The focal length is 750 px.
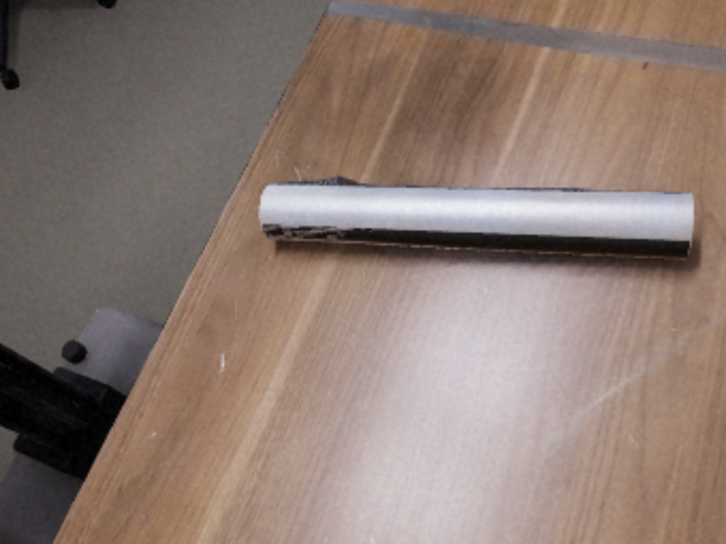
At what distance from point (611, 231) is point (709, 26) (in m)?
0.23

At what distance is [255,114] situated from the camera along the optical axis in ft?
6.10

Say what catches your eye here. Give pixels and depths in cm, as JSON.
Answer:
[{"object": "long white roll", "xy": [490, 218], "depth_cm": 54.5}]

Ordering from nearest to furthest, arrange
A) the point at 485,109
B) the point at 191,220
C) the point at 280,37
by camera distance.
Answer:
the point at 485,109 → the point at 191,220 → the point at 280,37

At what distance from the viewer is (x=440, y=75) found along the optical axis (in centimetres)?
66.8

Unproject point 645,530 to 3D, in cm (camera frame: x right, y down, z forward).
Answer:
(17.3, 15.9, 47.4)

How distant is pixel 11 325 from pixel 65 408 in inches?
25.06

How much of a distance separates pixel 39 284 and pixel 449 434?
1497 mm

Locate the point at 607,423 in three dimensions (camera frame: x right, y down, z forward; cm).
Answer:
(16.1, 10.0, 50.7)

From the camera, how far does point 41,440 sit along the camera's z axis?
116.9 cm

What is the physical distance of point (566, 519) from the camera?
0.49 m

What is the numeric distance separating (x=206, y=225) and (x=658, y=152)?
129.3 centimetres

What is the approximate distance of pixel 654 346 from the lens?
52.3 cm

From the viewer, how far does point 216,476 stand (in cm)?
54.7

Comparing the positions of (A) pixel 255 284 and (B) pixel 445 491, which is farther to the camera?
(A) pixel 255 284

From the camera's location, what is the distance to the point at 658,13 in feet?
2.12

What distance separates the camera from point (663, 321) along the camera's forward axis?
530 mm

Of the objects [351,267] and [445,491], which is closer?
[445,491]
